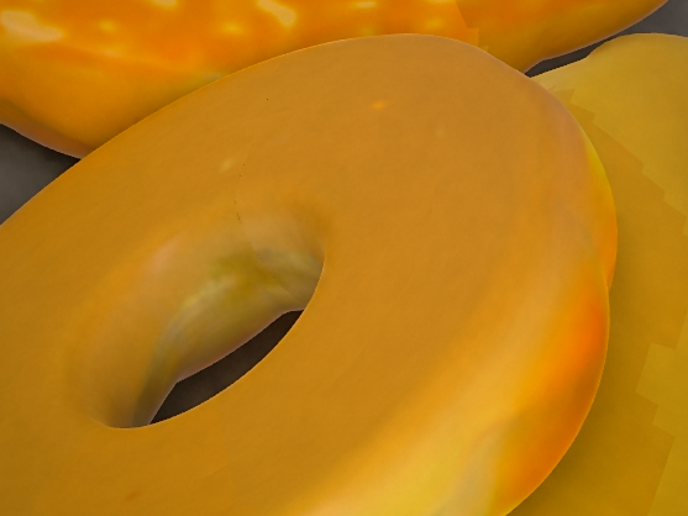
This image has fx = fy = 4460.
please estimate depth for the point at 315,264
0.543 m
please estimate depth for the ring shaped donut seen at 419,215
0.519 m
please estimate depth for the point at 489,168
0.519 m
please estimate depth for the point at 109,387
0.540 m
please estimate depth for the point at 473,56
0.541 m
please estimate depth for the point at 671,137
0.573 m
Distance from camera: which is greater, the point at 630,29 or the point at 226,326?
the point at 630,29
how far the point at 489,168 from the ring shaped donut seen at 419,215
0.010 m
